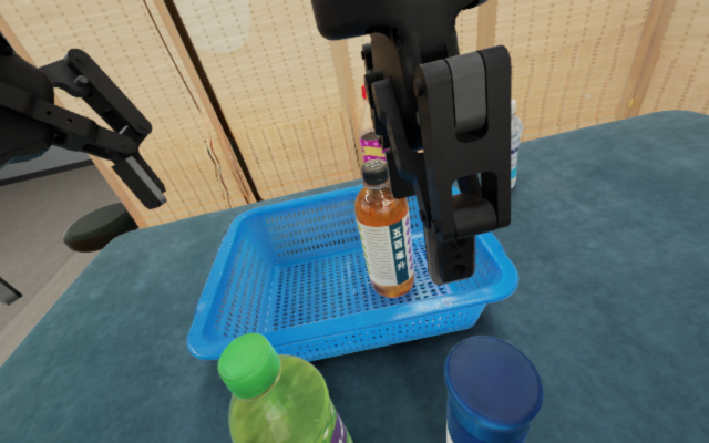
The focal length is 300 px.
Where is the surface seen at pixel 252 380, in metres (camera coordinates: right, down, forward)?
(-0.054, 0.084, 0.161)

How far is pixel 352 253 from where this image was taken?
52.7cm

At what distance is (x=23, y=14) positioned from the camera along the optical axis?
905 millimetres

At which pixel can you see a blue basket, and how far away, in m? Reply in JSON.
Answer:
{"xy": [257, 233], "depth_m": 0.507}

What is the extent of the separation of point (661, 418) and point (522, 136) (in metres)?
1.162

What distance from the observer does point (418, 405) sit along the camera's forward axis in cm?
31.7

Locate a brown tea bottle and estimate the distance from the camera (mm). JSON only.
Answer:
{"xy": [377, 205], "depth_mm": 339}

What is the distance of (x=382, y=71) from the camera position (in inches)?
5.90

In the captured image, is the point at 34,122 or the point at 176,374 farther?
the point at 176,374

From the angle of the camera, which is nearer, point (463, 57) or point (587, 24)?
point (463, 57)

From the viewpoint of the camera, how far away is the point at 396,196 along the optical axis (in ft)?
0.755

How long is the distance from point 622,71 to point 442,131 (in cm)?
142.1

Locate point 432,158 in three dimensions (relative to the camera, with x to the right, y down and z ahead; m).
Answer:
(0.025, -0.020, 0.096)

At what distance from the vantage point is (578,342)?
0.338 meters

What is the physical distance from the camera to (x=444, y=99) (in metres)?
0.087

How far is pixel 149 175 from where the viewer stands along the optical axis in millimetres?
220

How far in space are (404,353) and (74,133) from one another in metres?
0.360

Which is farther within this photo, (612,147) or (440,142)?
(612,147)

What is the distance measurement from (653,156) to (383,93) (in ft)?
2.424
